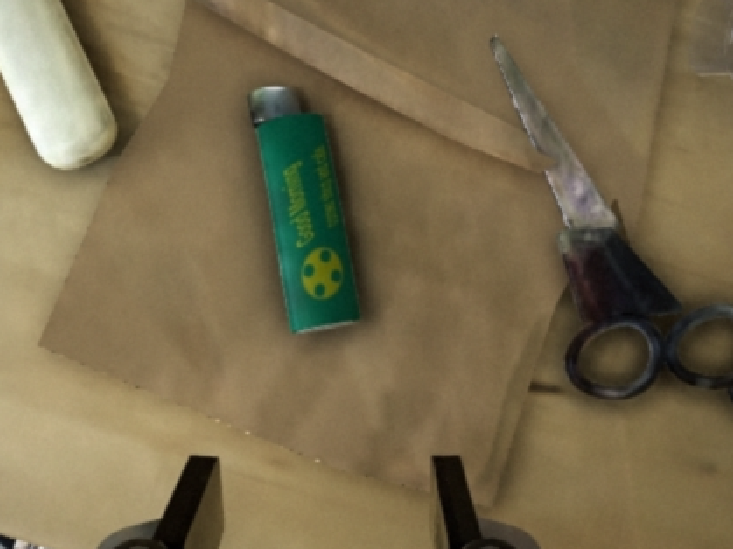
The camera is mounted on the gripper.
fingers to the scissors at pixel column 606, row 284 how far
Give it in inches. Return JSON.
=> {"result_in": 5.1}
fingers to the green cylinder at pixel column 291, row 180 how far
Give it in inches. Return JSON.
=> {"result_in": 4.4}
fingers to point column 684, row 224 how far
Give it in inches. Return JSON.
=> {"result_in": 6.6}
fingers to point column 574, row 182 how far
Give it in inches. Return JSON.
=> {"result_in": 5.8}
